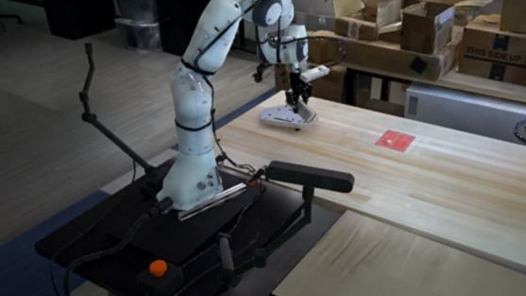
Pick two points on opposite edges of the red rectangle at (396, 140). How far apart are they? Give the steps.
True size ~ 19.7 cm
Edges: (373, 135), (418, 146)
Size in the image = sqrt((418 - 373)**2 + (146 - 135)**2) = 46 px
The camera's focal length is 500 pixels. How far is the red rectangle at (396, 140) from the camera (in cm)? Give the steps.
Distance from the camera = focal length * true size / size in the image = 500 * 19.7 / 46 = 214.1 cm
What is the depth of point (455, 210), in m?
1.67
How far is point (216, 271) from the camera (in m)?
1.39
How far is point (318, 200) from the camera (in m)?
1.75
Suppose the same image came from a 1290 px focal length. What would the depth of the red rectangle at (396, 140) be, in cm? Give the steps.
Distance from the camera = focal length * true size / size in the image = 1290 * 19.7 / 46 = 552.5 cm
